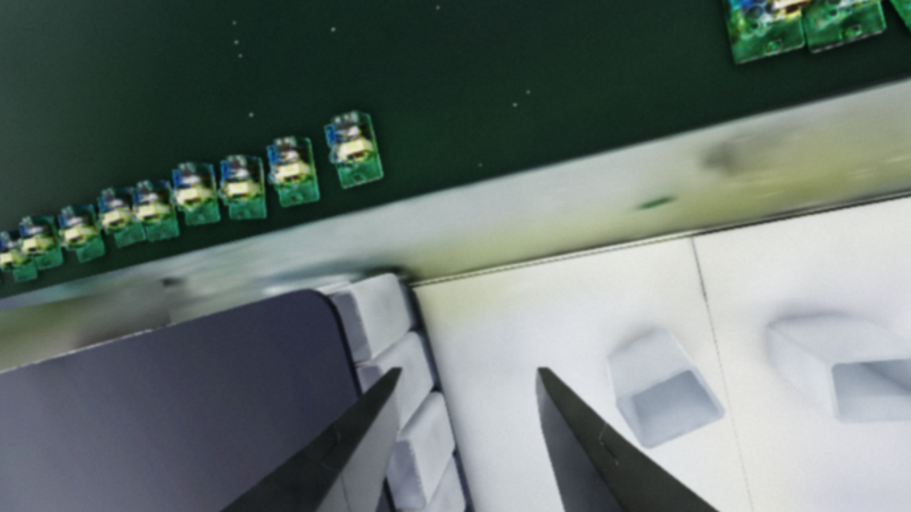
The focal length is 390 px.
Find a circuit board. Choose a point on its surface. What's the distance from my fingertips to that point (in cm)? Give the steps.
Where the fingertips would meet: pixel (470, 375), depth ≈ 14.2 cm
Circuit board: pixel (232, 191), depth ≈ 26.7 cm
Ahead = object depth − fingertip depth = 26.7 − 14.2 = 12.5 cm
Right of the fingertips ≈ -16.2 cm
Down from the fingertips ≈ -7.8 cm
Distance = √(ahead² + right² + down²) = √(12.5² + (-16.2)² + (-7.8)²) = 21.9 cm
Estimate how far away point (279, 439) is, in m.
0.199
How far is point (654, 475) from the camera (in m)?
0.085
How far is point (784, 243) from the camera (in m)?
0.187
